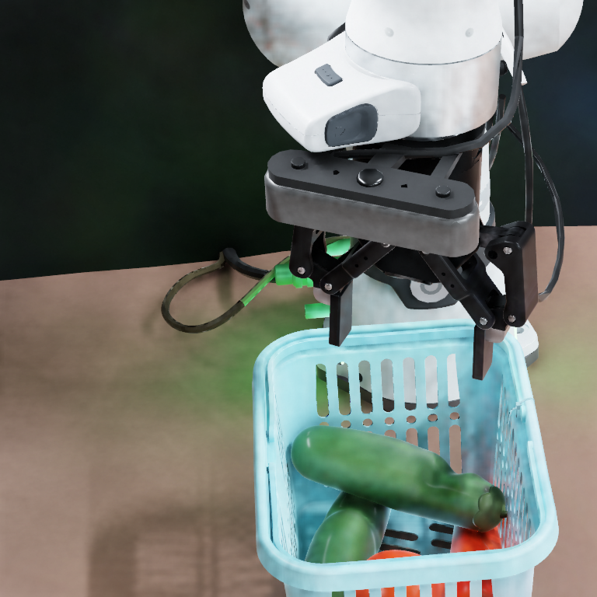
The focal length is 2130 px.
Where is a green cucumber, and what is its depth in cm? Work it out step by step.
Position in the image: (341, 452)
Opposite edges: (389, 508), (412, 443)
Span in the image = √((412 − 389)² + (508 − 443)²) = 69 px
Physical span ≈ 5.1 cm
Distance = focal length × physical span / span in the image = 2130 × 5.1 / 69 = 157.4 cm
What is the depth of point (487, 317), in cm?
126.2
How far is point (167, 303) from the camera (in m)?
1.857
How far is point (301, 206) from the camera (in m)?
1.170
